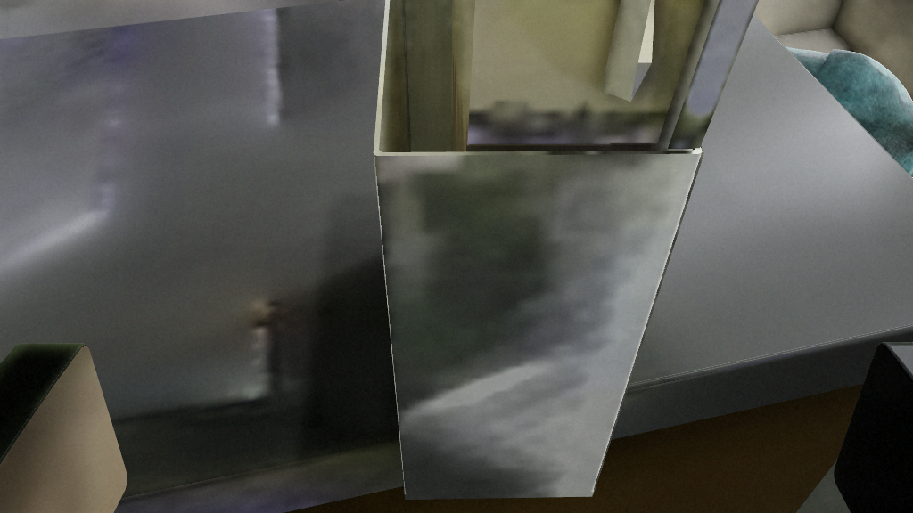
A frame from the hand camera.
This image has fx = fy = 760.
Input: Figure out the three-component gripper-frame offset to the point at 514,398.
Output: 1.3 centimetres to the right, then 7.7 centimetres down, then 7.8 centimetres forward
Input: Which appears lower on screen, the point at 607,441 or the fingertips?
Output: the point at 607,441
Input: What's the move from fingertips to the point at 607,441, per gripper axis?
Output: 4.2 centimetres to the right, then 10.0 centimetres down, then 8.6 centimetres forward
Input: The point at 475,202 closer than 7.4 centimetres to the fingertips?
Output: yep
